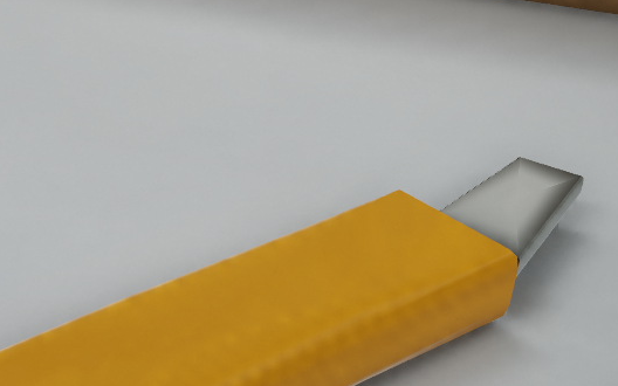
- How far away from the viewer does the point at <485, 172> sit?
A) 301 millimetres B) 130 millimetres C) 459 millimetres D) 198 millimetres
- C)
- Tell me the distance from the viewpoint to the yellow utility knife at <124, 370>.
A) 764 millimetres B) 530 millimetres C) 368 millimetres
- C)
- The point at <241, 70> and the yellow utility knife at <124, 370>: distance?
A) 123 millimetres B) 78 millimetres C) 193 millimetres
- A)
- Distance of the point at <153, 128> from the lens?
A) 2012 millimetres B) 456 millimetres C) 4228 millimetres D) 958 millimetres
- B)
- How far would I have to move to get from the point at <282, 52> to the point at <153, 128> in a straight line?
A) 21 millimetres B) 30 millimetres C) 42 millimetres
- C)
